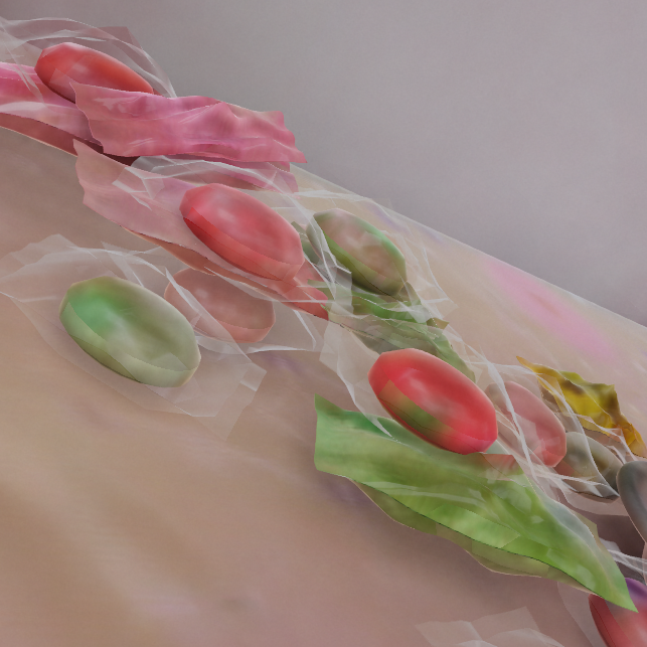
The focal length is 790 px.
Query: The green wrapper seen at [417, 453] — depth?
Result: approximately 5.5 inches
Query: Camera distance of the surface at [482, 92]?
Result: approximately 13.9 inches
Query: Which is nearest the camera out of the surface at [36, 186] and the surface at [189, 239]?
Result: the surface at [189, 239]
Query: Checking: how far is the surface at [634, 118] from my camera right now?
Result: approximately 15.5 inches
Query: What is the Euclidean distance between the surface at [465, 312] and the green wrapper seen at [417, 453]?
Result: approximately 6.5 inches
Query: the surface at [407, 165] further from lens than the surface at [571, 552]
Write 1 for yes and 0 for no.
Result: 1
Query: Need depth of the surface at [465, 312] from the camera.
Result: approximately 11.8 inches
